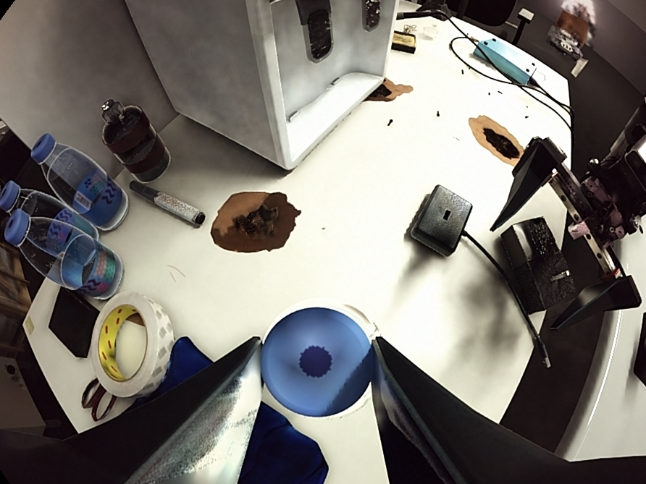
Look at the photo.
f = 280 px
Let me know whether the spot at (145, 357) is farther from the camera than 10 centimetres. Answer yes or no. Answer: Yes.
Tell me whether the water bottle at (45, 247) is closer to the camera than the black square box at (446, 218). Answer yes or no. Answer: Yes.
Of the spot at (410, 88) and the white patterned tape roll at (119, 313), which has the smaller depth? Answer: The white patterned tape roll at (119, 313), I think.
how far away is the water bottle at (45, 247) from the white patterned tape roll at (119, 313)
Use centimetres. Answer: My estimate is 11 centimetres.
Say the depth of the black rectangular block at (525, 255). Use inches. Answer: That's 10 inches.
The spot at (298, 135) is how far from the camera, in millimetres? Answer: About 324 millimetres from the camera.
